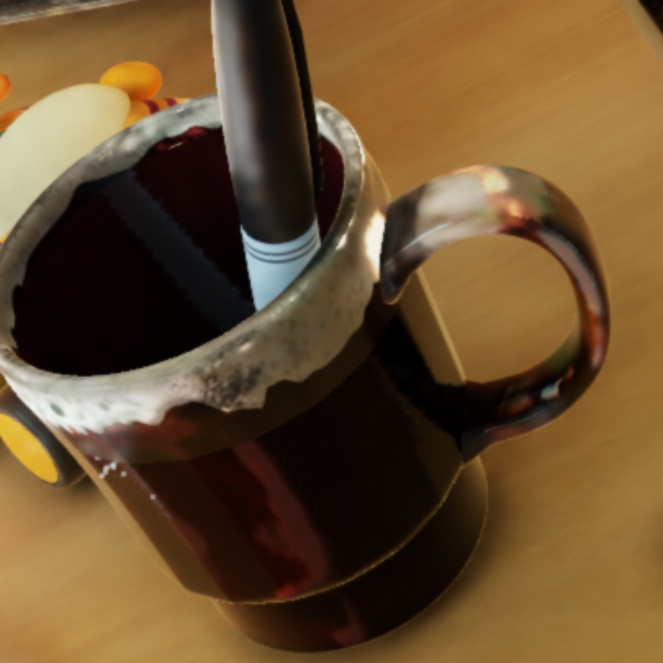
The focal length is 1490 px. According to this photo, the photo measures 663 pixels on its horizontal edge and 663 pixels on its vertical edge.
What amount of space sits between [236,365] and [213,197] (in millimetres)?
71

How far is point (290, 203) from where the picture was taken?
0.225 meters

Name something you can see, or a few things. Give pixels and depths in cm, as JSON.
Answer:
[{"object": "dark cup", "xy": [126, 354], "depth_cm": 29.4}]

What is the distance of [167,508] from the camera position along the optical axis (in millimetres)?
250

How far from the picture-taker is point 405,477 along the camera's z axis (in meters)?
0.256

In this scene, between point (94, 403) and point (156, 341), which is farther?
point (156, 341)

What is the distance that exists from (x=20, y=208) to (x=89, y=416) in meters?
0.110

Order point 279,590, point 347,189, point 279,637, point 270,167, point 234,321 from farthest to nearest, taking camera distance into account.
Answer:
1. point 234,321
2. point 279,637
3. point 279,590
4. point 347,189
5. point 270,167

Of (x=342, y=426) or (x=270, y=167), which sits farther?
(x=342, y=426)

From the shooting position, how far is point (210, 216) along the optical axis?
0.293 m

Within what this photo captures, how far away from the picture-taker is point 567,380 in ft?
0.836

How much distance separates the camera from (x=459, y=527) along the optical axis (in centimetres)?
28.1

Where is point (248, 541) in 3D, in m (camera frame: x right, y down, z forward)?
(-0.014, 0.036, 0.252)

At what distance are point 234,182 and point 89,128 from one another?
0.126 m

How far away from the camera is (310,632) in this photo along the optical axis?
279 mm

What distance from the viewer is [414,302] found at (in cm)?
25.4

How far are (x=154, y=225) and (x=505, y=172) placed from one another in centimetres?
8.2

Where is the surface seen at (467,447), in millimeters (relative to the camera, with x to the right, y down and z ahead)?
(24, 21, 269)
